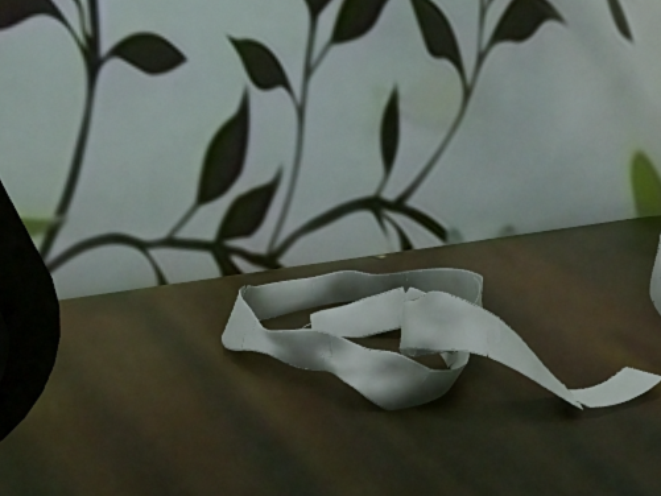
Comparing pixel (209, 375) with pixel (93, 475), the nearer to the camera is pixel (93, 475).
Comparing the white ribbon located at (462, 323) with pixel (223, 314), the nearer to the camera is the white ribbon located at (462, 323).
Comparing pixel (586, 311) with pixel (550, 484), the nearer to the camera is pixel (550, 484).
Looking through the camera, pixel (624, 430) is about 22 in away.
